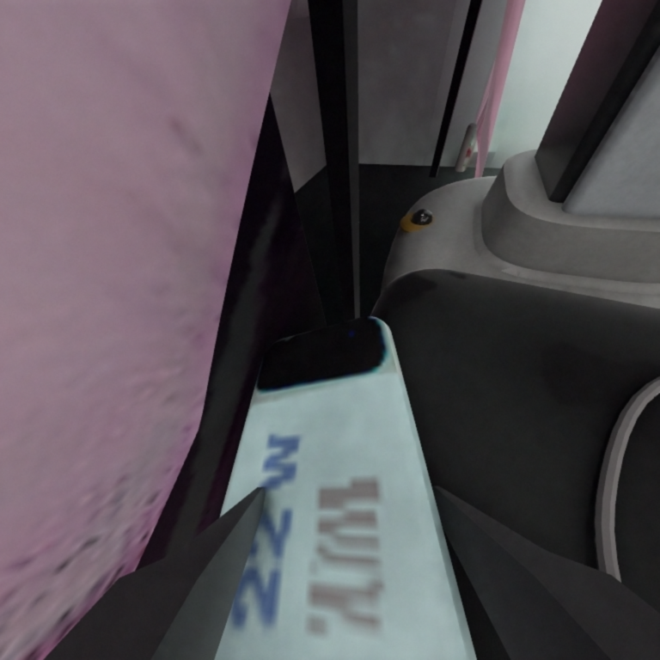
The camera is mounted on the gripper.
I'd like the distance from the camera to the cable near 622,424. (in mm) 69 millimetres
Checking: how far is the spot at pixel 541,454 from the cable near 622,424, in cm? 2.9 centimetres
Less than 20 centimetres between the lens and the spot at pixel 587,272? No
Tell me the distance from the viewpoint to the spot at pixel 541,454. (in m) 0.070 metres
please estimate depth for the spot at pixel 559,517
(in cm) 6.1 centimetres
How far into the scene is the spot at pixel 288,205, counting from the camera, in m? 0.093 metres
